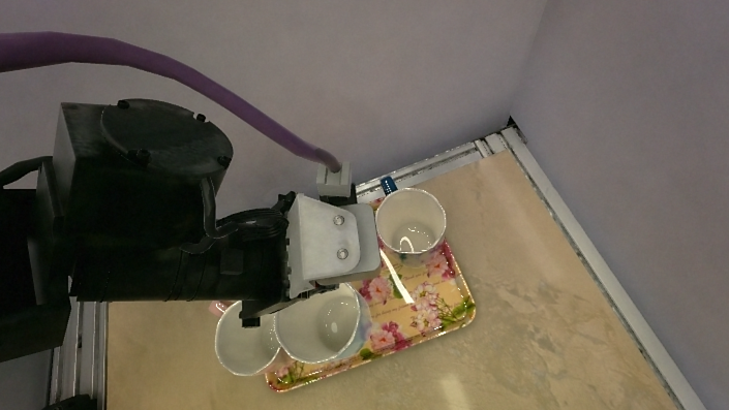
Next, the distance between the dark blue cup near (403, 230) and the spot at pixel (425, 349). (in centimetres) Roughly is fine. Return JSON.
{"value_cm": 16}

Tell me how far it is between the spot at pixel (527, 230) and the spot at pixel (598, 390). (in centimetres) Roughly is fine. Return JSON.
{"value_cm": 21}

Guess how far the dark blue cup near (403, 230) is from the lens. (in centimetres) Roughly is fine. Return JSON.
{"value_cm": 50}

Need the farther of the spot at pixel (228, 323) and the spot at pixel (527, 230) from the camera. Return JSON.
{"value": "spot at pixel (527, 230)"}

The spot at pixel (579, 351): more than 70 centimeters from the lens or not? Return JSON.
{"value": false}

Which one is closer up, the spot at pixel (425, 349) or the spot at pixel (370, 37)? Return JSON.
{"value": "spot at pixel (370, 37)"}

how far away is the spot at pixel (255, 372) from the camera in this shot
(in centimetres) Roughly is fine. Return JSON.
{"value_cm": 35}

